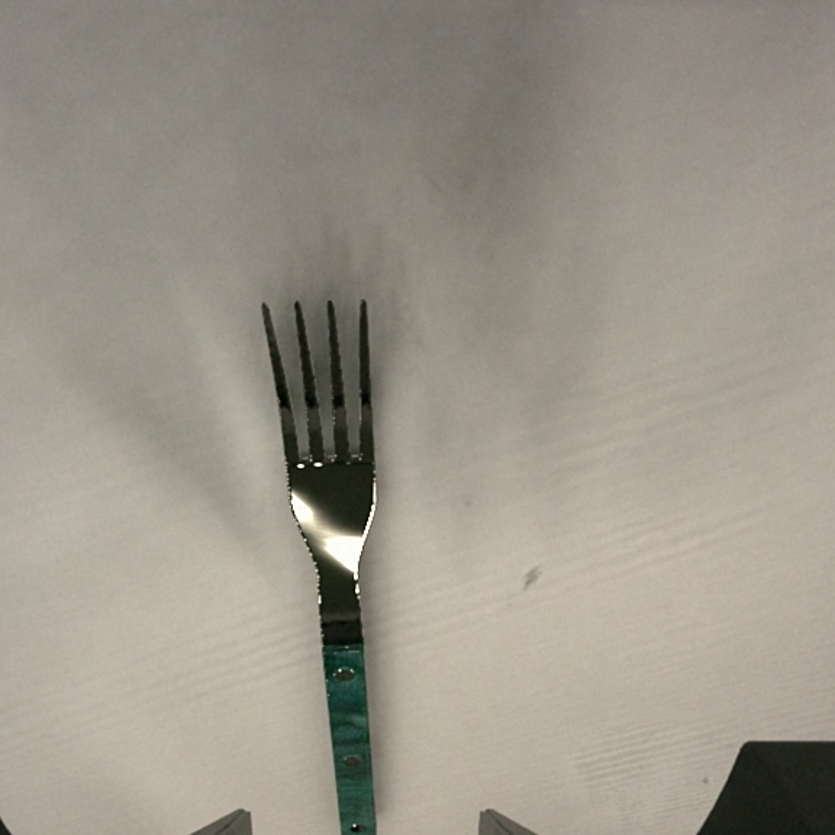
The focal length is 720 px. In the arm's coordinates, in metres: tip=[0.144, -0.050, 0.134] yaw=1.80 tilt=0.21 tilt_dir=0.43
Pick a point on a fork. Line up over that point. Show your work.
Fork: pixel (322, 515)
Spot straight below the gripper: (360, 620)
Gap right in the picture ≈ -0.009 m
Gap up in the picture ≈ 0.032 m
Picture right, in the arm's axes = (cos(yaw), sin(yaw)) = (cos(1.80), sin(1.80)) = (-0.227, 0.974)
Picture up, in the arm's axes = (-sin(yaw), cos(yaw)) = (-0.974, -0.227)
Move = gap right × picture right + gap up × picture up = -0.009 × (-0.227, 0.974) + 0.032 × (-0.974, -0.227) = (-0.029, -0.016) m
New position = tip + move = (0.144, -0.050) + (-0.029, -0.016) = (0.115, -0.066) m
Distance to move = √((-0.029)² + (-0.016)²) = 0.033 m
Lined up before the move (within 0.02 m)? 0.033 ≥ 0.02, so no
